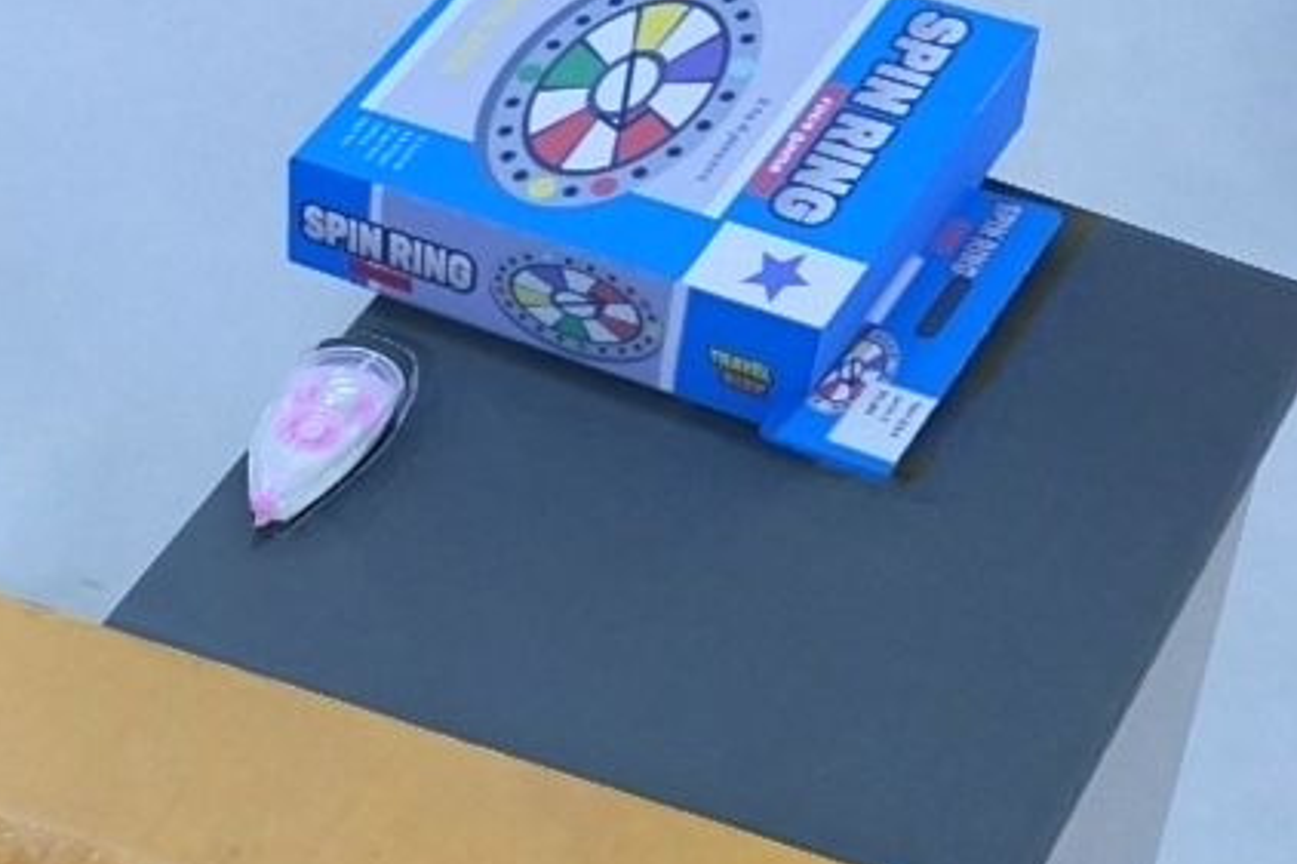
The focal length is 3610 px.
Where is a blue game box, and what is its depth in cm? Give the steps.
Location: (822, 299)
Endpoints: (393, 43), (1023, 278)
Size in pixels = √((1023 - 393)² + (278 - 43)²) = 672 px
Real size ≈ 25.2 cm
Depth = focal length × real size / size in pixels = 3610 × 25.2 / 672 = 135.4 cm
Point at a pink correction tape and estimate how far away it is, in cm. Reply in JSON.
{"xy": [315, 413], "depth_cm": 125.5}
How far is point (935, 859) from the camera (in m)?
1.14
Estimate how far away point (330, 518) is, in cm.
124.0
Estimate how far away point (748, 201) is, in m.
1.30
